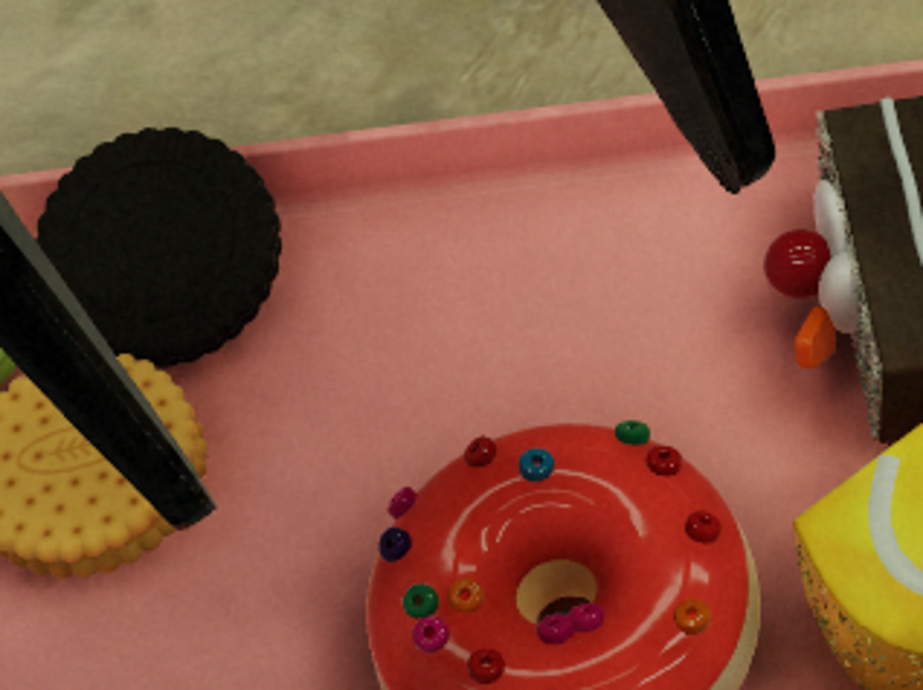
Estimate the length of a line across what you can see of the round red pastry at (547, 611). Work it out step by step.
Physical size ≈ 6.8 cm
Edges: (369, 643), (757, 575)
Size in pixels = √((757 − 369)² + (643 − 575)²) = 394 px
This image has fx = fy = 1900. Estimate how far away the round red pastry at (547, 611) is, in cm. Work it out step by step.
Depth = focal length × physical size / size in pixels = 1900 × 6.8 / 394 = 32.8 cm
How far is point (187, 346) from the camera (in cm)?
38.5
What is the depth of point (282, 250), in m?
0.403
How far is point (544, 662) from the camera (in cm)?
32.0
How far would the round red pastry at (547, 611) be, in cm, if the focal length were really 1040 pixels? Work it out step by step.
Depth = focal length × physical size / size in pixels = 1040 × 6.8 / 394 = 17.9 cm
